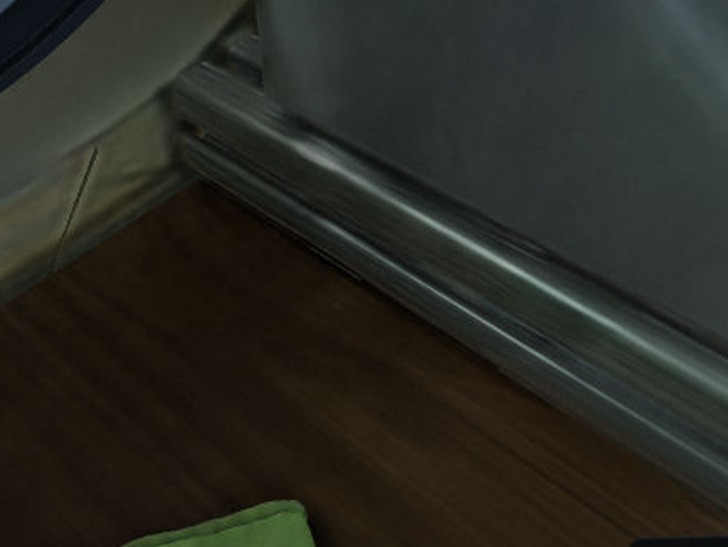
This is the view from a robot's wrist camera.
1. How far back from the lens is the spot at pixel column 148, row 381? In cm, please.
21.7 cm
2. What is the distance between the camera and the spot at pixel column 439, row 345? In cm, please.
22.7 cm
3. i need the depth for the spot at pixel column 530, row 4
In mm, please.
160 mm
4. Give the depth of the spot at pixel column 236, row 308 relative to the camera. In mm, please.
235 mm
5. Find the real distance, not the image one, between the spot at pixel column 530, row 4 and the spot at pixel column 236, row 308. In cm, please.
12.1 cm
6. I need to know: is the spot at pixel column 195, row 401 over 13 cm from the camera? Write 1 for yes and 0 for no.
1
